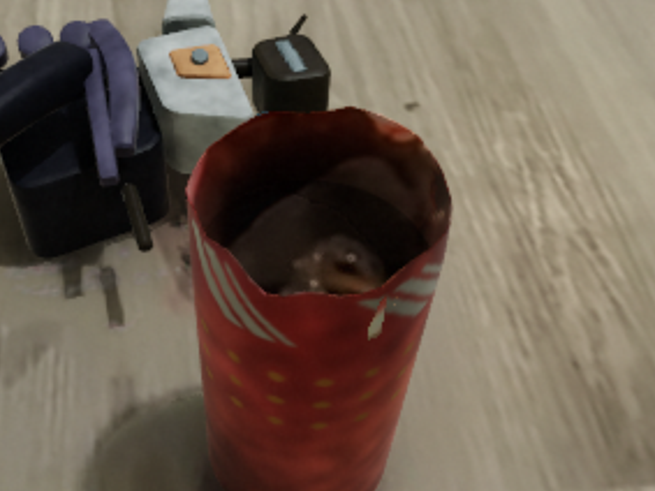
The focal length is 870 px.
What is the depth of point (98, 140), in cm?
29.6
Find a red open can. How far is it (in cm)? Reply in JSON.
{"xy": [327, 306], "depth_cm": 17.8}
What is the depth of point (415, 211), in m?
0.217
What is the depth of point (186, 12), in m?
0.357
